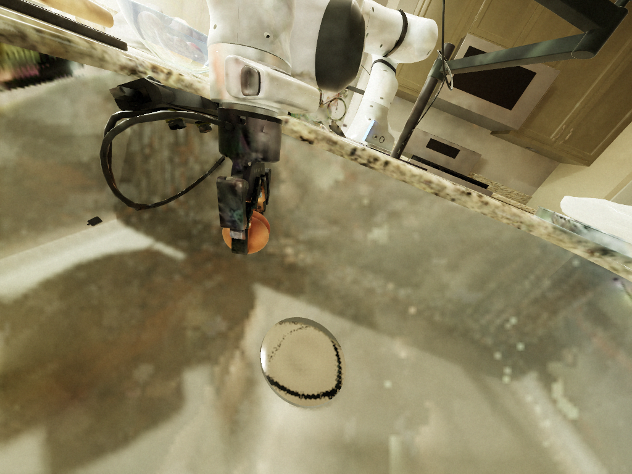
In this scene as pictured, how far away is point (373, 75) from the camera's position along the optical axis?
2.510ft

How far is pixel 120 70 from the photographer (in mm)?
286

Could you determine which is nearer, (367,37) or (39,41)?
(39,41)

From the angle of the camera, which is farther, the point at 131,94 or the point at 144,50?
the point at 144,50

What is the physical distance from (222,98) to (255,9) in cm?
8.0

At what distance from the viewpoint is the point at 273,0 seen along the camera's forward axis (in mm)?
194

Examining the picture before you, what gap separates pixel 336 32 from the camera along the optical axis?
0.254 metres

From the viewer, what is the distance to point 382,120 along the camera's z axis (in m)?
0.810

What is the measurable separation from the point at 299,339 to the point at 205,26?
186.9 cm

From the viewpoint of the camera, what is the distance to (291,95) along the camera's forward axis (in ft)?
0.631

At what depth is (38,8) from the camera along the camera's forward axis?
0.710 ft

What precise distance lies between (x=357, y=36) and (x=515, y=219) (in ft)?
1.194

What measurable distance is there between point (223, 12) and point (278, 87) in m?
0.093

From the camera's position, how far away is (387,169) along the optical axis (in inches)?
13.89

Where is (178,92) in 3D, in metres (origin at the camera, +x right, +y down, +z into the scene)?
(-0.137, -0.144, 0.214)

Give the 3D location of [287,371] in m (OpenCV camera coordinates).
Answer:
(-0.033, 0.153, 0.245)

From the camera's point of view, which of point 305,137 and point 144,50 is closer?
point 305,137

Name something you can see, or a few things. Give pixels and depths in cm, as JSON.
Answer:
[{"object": "orange fruit", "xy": [257, 237], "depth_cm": 29.3}, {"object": "dark ribbed mat", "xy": [100, 36], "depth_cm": 26.8}]
